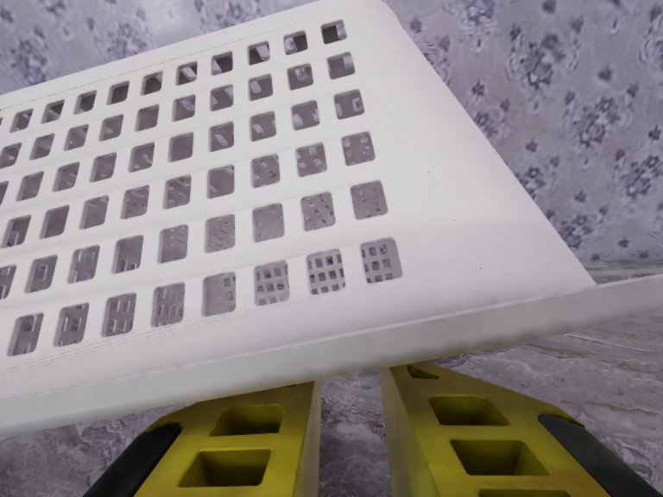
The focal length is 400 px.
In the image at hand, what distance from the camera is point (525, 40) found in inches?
14.74

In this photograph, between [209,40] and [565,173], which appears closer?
[209,40]

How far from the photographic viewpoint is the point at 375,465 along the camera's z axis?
31.1cm

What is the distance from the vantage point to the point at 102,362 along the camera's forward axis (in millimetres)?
77

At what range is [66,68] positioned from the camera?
1.413 ft

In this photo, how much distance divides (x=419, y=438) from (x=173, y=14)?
452 millimetres

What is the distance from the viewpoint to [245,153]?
0.093m

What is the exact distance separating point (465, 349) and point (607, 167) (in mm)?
475

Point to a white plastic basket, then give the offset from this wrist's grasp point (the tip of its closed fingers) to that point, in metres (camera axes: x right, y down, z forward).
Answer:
[442, 176], offset (0.017, -0.045, -0.014)

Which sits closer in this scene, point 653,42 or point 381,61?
point 381,61

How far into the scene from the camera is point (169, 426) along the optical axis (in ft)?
0.207

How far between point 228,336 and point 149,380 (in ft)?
0.055

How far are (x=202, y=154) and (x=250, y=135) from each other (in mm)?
12

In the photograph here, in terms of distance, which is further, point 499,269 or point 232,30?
point 232,30

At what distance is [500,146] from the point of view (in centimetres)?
42.8

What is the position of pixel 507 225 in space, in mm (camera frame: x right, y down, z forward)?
(32, -4, 74)

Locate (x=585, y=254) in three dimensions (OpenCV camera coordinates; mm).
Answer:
(307, 8, 488)

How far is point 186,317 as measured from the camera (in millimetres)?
76
